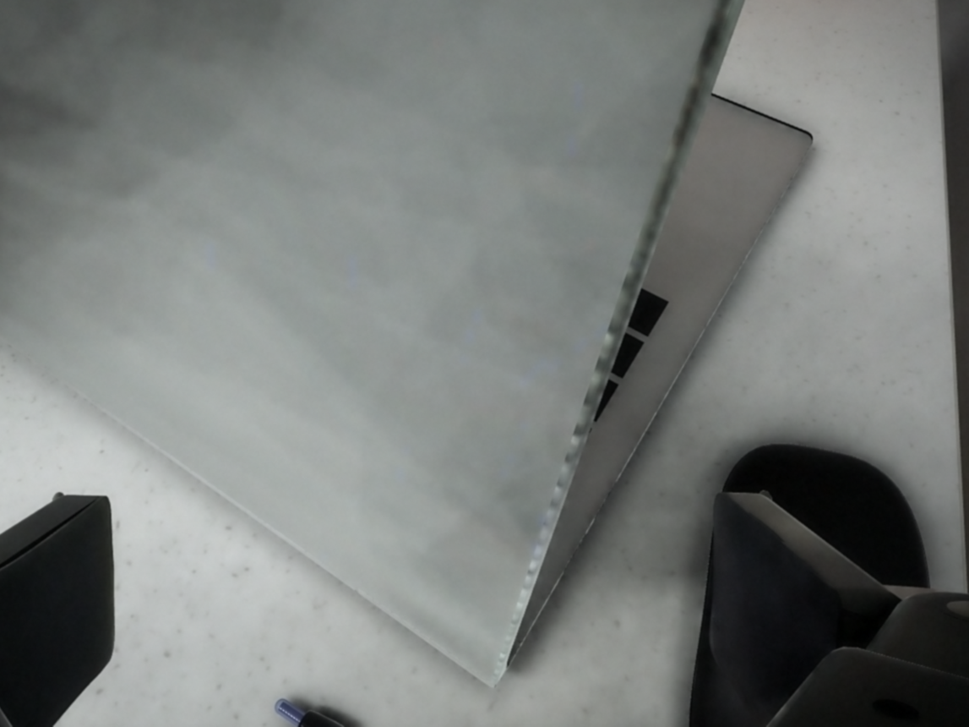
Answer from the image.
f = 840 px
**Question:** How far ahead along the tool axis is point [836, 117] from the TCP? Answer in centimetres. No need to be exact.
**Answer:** 22 centimetres

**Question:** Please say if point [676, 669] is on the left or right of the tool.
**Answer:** right

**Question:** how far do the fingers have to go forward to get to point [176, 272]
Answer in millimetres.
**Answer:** 54 millimetres

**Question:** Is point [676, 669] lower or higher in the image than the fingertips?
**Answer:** lower

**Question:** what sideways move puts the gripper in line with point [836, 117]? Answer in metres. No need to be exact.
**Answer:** 0.17 metres right

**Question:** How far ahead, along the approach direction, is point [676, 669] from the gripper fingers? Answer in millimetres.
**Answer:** 122 millimetres

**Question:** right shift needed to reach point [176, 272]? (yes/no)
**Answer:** no

